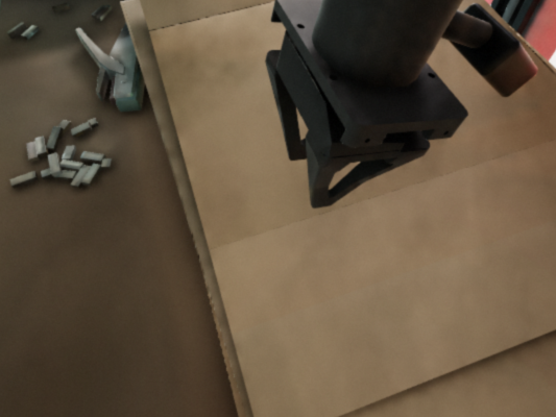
- Let me know the depth of the surface at (182, 72). I need it in centimeters. Just the number.
= 42.2
- Let me know the depth of the surface at (470, 14). I need it in centimeters. Just the number.
= 22.1
- Let me know the depth of the surface at (163, 410). I need it in centimeters. Just the number.
= 30.3
- Let me know the depth of the surface at (404, 412). I need it in centimeters. Just the number.
= 25.8
- Let me know the depth of the surface at (417, 326). I need it in centimeters. Just the number.
= 28.4
- Let me know the depth of the surface at (147, 400). I need it in centimeters. Just the number.
= 30.7
- i need the depth for the surface at (1, 43)
I need it in centimeters. Just the number.
= 54.3
- The surface at (147, 400) to the surface at (417, 326), how far, in centimeters? Just the number.
= 20.9
